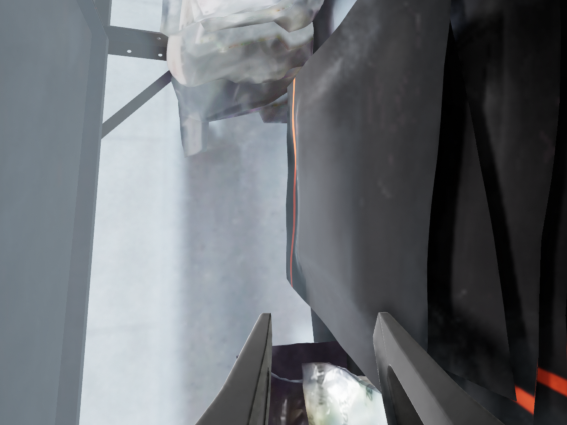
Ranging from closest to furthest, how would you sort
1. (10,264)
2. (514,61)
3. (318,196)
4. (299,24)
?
(514,61) < (318,196) < (10,264) < (299,24)

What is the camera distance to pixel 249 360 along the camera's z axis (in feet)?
0.23

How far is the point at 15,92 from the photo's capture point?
1.103 feet

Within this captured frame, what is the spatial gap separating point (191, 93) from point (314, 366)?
1.706 ft

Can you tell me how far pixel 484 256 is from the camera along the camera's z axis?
0.11 m

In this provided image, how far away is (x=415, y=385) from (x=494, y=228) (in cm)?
9.2

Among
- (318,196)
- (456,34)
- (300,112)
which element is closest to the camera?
(456,34)

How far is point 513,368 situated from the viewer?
0.12 m

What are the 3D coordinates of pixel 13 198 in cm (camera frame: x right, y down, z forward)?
(-29.1, -1.5, 32.9)

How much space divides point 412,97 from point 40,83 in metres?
0.46

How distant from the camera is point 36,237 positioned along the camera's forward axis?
1.218ft

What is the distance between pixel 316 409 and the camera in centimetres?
24.5

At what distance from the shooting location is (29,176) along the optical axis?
358mm

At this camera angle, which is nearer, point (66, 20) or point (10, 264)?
point (10, 264)

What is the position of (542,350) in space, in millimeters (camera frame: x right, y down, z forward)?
(117, 62, 131)

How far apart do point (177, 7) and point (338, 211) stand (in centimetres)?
55.2

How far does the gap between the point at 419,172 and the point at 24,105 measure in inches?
17.22

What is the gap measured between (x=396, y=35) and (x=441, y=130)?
46 millimetres

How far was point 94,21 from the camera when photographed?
53.4 cm

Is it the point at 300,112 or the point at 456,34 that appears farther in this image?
the point at 300,112

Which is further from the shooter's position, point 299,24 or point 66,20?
point 66,20

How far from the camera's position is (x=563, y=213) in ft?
0.40

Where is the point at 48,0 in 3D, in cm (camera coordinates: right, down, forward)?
(-31.5, -28.5, 40.8)
